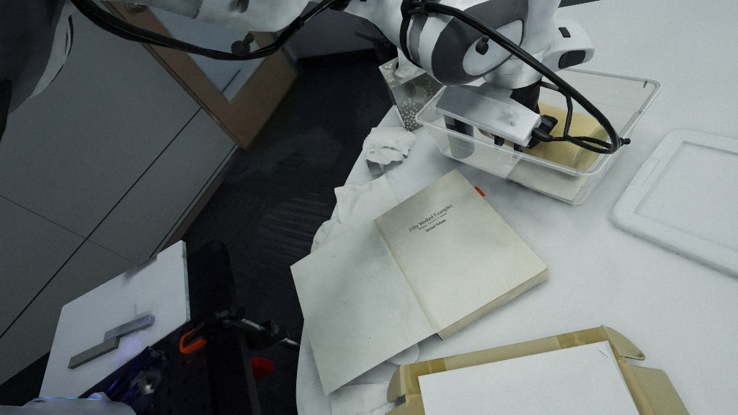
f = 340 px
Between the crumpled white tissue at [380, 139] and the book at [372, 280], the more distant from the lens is the crumpled white tissue.
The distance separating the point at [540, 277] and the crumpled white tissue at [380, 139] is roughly 426 millimeters.
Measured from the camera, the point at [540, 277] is 480 millimeters away.
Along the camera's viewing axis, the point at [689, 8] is 691 millimeters out.
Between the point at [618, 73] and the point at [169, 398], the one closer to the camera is the point at [169, 398].
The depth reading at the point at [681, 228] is 460 millimeters.
